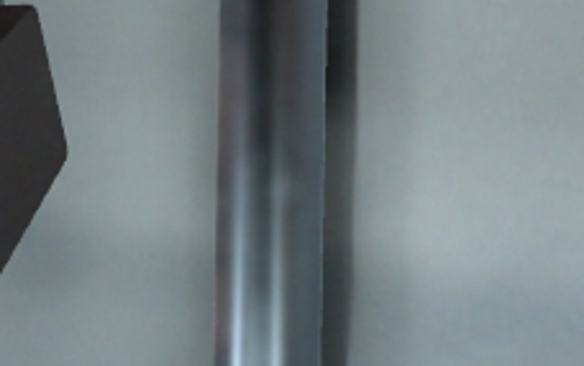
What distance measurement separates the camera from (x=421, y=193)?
111 millimetres

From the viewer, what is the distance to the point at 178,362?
0.123 metres

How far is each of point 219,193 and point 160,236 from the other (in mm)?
17

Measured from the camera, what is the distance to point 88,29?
0.408 ft

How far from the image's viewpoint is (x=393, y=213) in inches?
4.42

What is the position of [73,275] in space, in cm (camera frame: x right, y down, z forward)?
(-2.8, 1.2, 12.7)

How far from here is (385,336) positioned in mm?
114

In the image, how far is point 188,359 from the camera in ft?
0.401

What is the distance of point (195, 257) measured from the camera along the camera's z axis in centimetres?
12.1

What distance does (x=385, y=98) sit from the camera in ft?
0.367

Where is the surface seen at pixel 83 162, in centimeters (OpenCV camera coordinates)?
(-2.7, -0.3, 12.5)

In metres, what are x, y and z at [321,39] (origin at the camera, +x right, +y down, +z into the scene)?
(0.003, -0.016, 0.107)

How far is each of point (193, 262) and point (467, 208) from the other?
0.117ft

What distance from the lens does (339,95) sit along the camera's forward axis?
11.4 centimetres
